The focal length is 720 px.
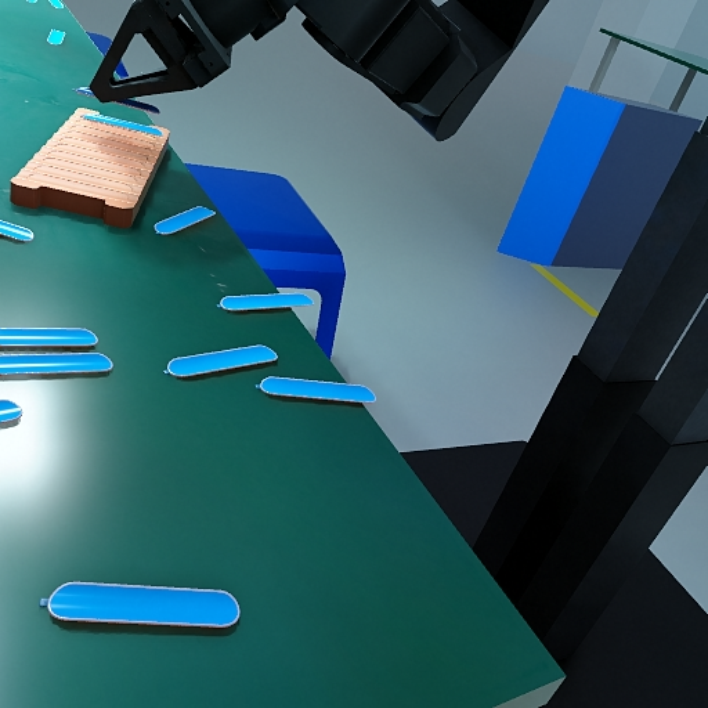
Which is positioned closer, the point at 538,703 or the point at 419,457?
the point at 538,703

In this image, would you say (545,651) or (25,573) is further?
(545,651)

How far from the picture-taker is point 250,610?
250 millimetres

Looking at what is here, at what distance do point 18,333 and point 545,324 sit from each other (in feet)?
6.82

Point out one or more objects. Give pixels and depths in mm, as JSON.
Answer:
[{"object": "blue rounded strip", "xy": [176, 599], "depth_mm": 244}, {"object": "grooved board", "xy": [115, 161], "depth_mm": 518}]

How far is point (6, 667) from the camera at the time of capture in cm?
21.1

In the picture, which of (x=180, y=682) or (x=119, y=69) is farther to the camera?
(x=119, y=69)

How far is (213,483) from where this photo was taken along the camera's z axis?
0.30 metres

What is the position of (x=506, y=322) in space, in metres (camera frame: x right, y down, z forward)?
(0.469, -0.095, 2.200)

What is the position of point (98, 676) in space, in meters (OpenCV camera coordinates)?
(-0.077, 0.097, 0.216)

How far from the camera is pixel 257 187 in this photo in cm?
133.6

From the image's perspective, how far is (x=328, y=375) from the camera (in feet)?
1.26

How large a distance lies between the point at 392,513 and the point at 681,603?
0.87 meters

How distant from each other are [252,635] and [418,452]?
897 millimetres

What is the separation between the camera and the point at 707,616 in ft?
3.27

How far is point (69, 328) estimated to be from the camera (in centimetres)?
35.3

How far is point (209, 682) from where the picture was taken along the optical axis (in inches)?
8.83

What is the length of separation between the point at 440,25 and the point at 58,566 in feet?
1.76
